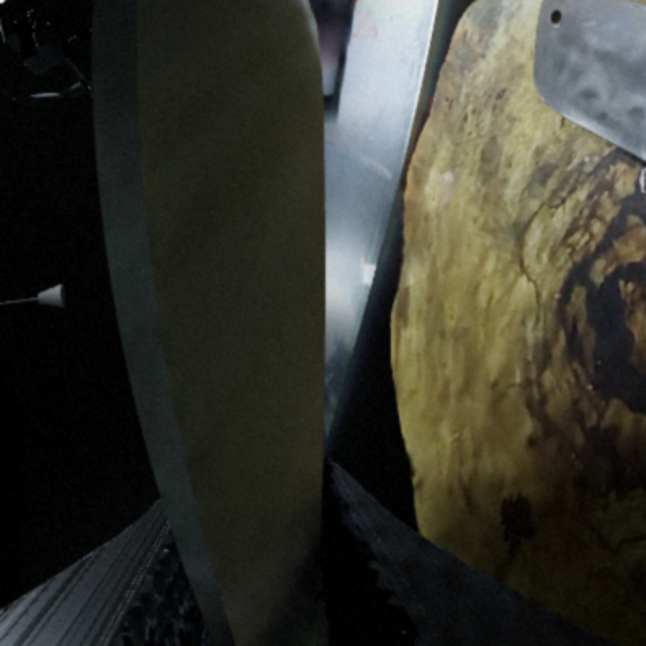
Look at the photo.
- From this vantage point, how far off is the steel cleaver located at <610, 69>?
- approximately 18.7 centimeters
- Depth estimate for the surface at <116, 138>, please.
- approximately 1.5 centimeters
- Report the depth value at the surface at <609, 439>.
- approximately 21.8 centimeters
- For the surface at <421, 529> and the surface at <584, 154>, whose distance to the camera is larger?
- the surface at <421, 529>
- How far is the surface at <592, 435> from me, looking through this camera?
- approximately 23.1 centimeters
